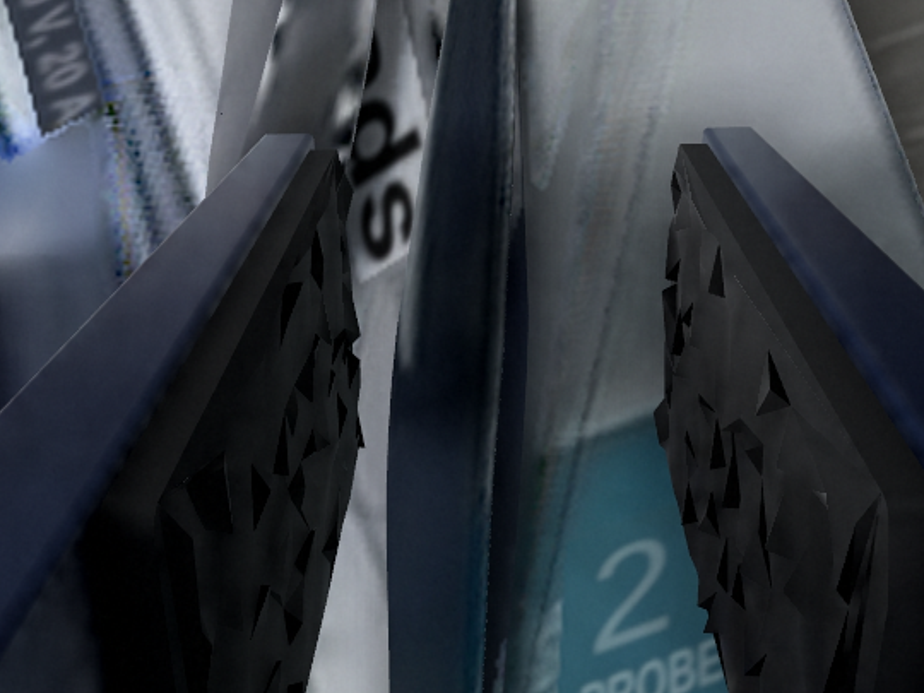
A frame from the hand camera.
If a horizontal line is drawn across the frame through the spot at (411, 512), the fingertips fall above it.
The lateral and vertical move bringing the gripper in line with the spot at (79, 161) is 4.2 cm to the left and 0.4 cm up.
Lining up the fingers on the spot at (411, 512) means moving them 0.9 cm to the left and 2.4 cm down.
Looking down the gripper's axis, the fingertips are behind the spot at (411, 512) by 0.7 cm.
